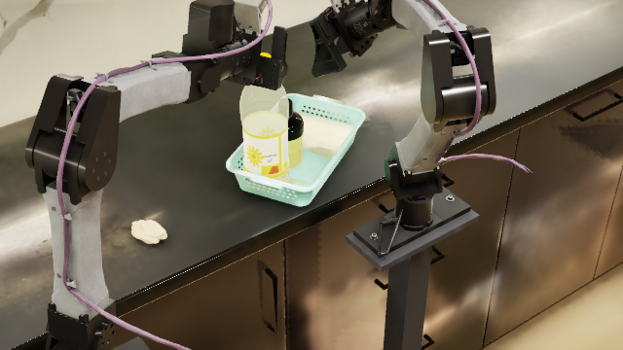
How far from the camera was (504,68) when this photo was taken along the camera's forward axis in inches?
79.72

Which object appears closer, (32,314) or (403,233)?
(32,314)

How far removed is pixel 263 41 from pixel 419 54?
36.0cm

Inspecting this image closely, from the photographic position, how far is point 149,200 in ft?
5.447

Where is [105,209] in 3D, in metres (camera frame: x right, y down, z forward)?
(-0.369, 0.062, 1.641)

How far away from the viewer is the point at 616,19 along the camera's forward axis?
2203 mm

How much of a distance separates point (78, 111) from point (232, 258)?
1.756ft

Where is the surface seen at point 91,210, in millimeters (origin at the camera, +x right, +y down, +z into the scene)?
(-277, 45, 1156)

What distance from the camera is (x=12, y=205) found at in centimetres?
164.9

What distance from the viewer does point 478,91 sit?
1260 mm

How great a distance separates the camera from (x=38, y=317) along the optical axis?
1433 mm

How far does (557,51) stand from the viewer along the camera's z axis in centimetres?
208.6

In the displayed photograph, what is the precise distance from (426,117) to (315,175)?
1.445ft

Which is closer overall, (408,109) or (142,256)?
(142,256)

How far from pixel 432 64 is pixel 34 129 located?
53.3cm

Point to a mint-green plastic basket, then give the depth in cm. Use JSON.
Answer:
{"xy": [306, 179], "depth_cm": 170.4}

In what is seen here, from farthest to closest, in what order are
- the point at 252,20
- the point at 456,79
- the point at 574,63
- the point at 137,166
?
1. the point at 574,63
2. the point at 137,166
3. the point at 252,20
4. the point at 456,79

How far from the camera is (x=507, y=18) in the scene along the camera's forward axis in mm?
2206
